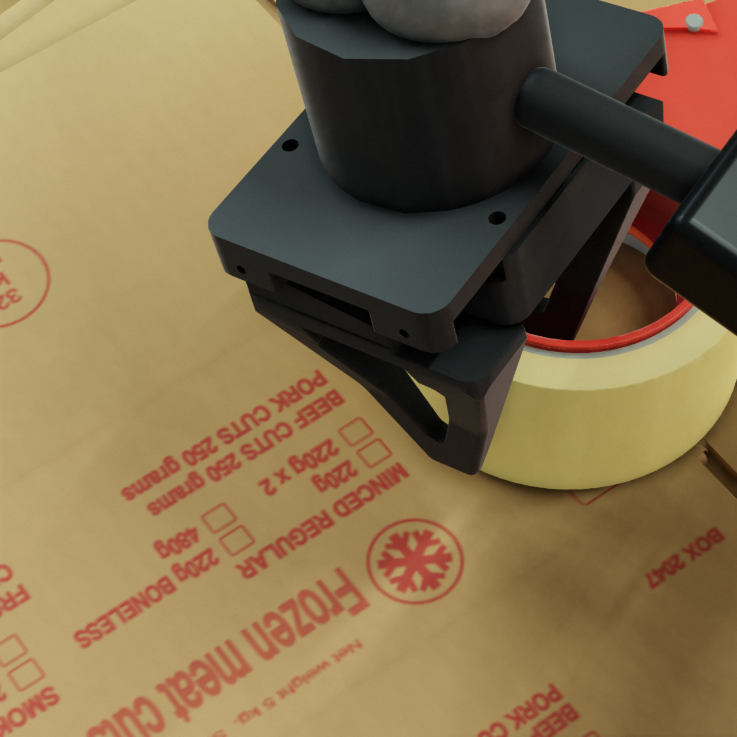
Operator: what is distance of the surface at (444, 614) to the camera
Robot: Approximately 0.562 meters
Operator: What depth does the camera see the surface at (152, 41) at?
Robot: Approximately 0.673 meters
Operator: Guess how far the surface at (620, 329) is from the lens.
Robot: Approximately 0.610 meters
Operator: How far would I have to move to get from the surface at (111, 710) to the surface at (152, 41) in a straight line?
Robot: Approximately 0.225 meters
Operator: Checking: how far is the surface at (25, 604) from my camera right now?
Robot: Approximately 0.565 meters
